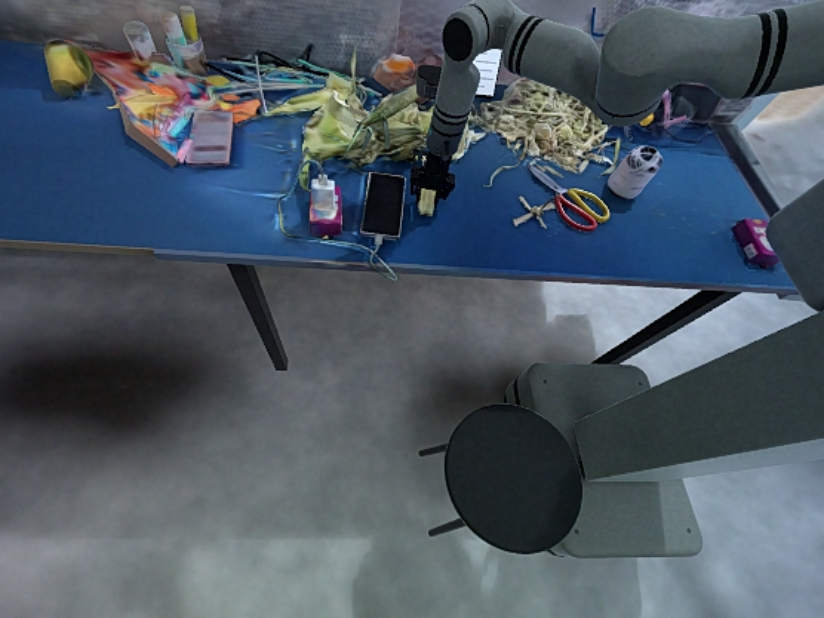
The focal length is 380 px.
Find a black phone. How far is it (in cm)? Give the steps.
Position in the image: (387, 214)
Edge pixels: (364, 203), (403, 209)
Span in the image = √((403 − 364)² + (209 − 203)²) = 39 px
Physical span ≈ 7.8 cm
Depth = focal length × physical span ÷ span in the image = 380 × 7.8 ÷ 39 = 76.0 cm
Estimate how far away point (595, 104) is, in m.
0.441
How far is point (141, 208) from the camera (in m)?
0.727
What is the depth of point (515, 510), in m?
0.826
